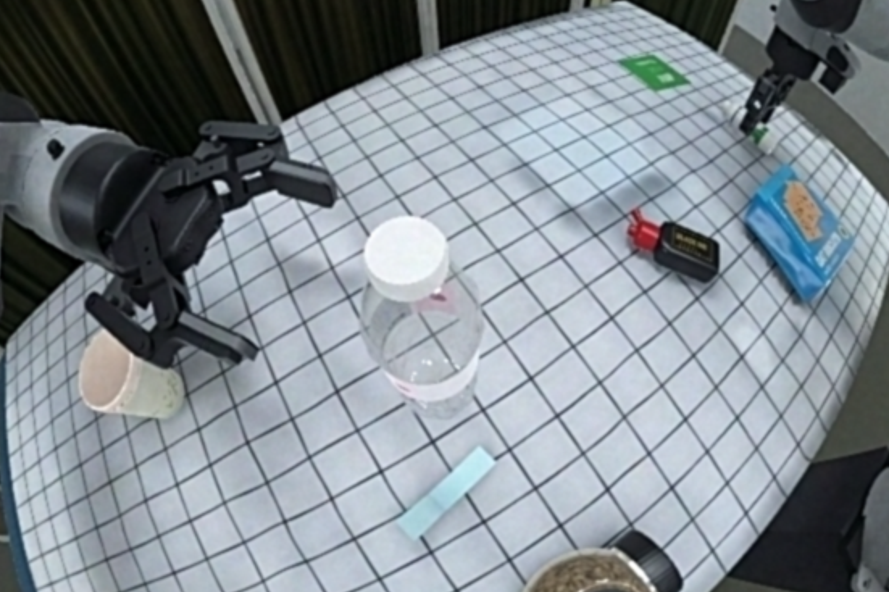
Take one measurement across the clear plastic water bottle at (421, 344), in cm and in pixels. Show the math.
Actual size: about 5.4 cm
Opposite edges: (372, 358), (485, 327)
Apparent size = sqrt((485 - 372)^2 + (358 - 327)^2) = 117 px
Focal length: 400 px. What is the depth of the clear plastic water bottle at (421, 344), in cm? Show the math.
Depth = focal length * actual size / apparent size = 400 * 5.4 / 117 = 18.5 cm
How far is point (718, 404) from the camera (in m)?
0.30
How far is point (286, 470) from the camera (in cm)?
30.2
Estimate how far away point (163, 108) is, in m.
0.64
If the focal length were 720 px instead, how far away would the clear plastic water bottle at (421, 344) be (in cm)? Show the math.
Depth = focal length * actual size / apparent size = 720 * 5.4 / 117 = 33.2 cm
